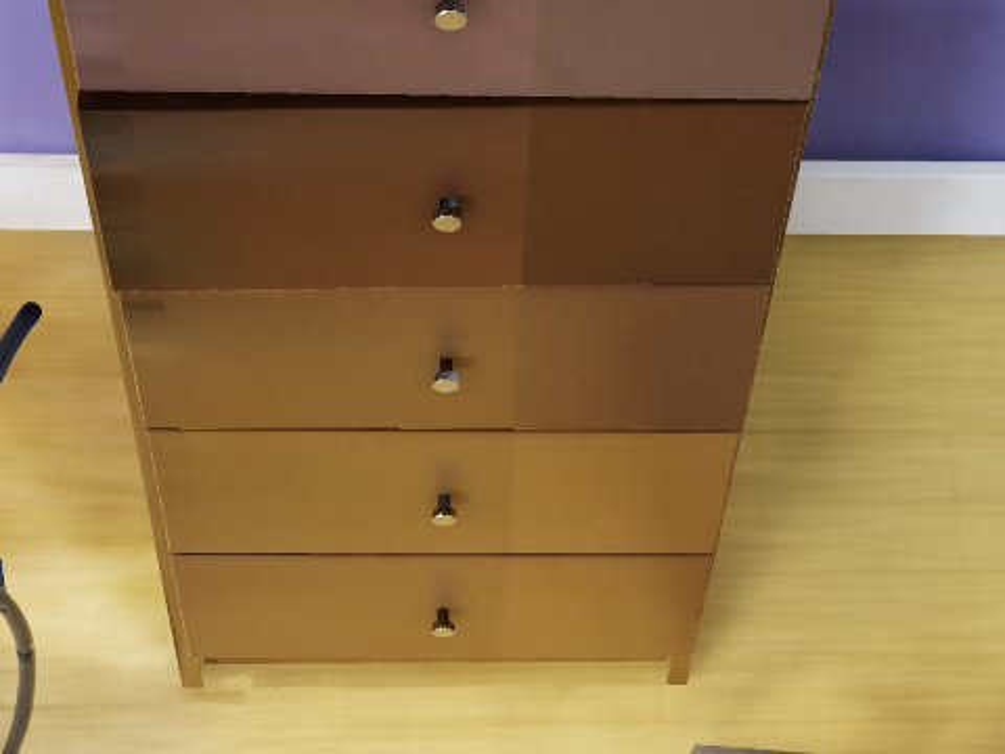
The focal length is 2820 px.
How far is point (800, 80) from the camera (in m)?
1.362
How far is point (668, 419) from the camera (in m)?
1.672
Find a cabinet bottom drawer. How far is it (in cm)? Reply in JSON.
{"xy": [568, 600], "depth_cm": 190.0}
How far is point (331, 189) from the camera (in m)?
1.422
